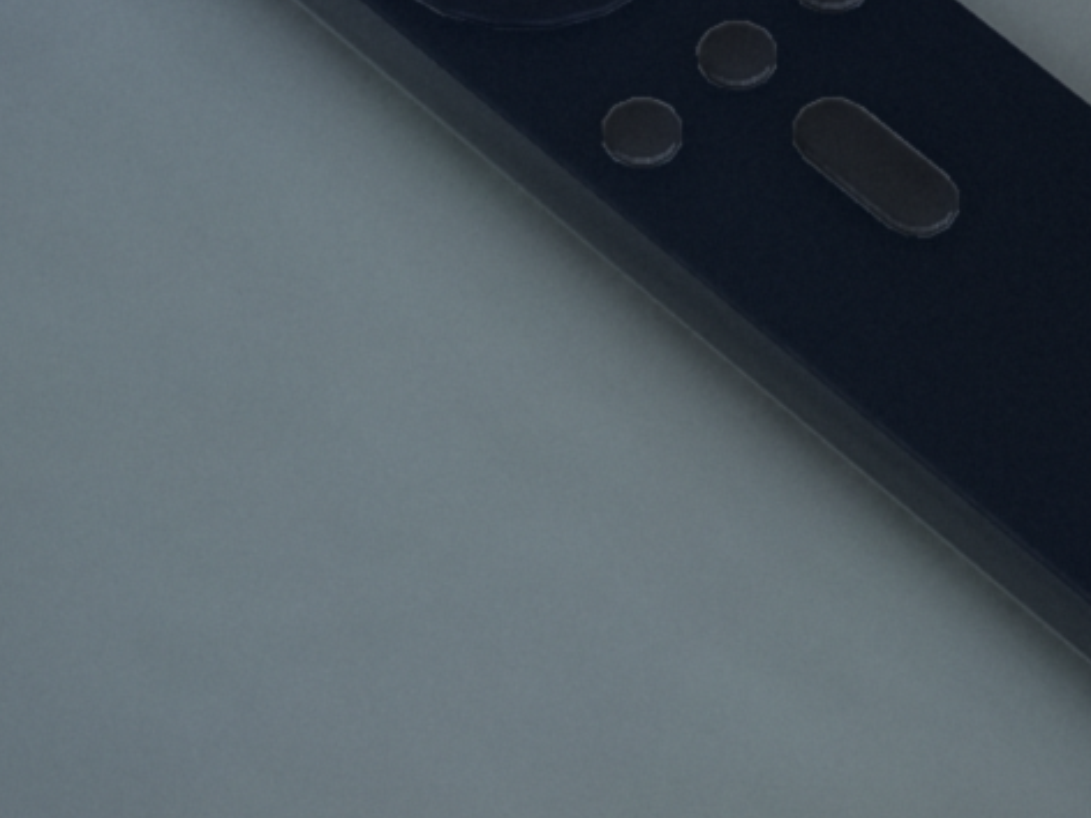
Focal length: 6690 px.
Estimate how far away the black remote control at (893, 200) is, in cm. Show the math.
Real size ≈ 3.8 cm
Edge pixels: (746, 378), (1021, 48)
Size in pixels = √((1021 - 746)² + (378 - 48)²) = 430 px
Depth = focal length · real size / size in pixels = 6690 · 3.8 / 430 = 59.1 cm
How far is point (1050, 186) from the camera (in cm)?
56.6
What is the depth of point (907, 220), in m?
0.563
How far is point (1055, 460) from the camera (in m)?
0.551
